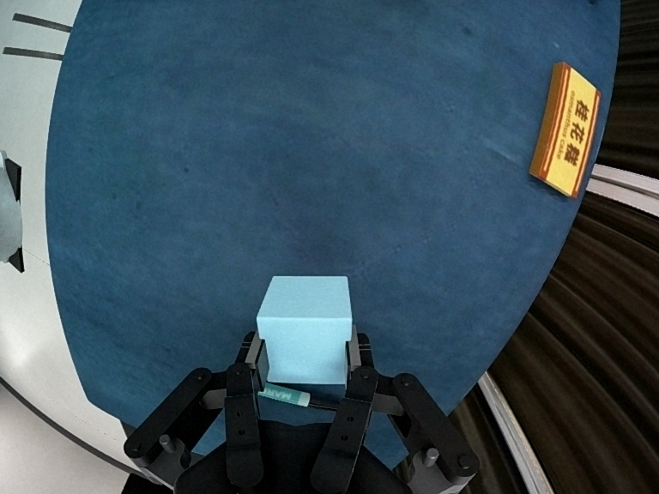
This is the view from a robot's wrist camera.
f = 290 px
Find which of the teal marker at (273,389) and the light blue cube at (300,326) lies farther from the camera.

The teal marker

Find which of the spot at (448,480) and the spot at (576,140) lies farther from the camera.

The spot at (576,140)

Find which of the spot at (334,437) and the spot at (401,381) lies farther from the camera.

The spot at (401,381)

Find which of the spot at (337,473) and the spot at (593,109) lies farther from the camera.

The spot at (593,109)

What's the distance to the spot at (269,459) from the camera position?

Approx. 0.080 metres

